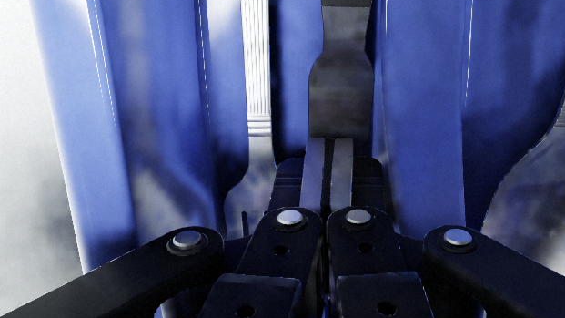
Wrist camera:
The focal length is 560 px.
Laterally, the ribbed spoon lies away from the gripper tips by 6.5 centimeters to the right.
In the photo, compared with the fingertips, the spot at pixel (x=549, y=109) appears higher.
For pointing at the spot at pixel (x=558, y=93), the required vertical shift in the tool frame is up.
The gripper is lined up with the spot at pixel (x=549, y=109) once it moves 5.9 centimeters to the right and 1.5 centimeters up.
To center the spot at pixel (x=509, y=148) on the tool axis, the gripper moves 4.9 centimeters to the right and 0.4 centimeters up.
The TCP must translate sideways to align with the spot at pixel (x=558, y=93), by 6.1 centimeters to the right.
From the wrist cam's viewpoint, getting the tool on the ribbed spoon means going down.
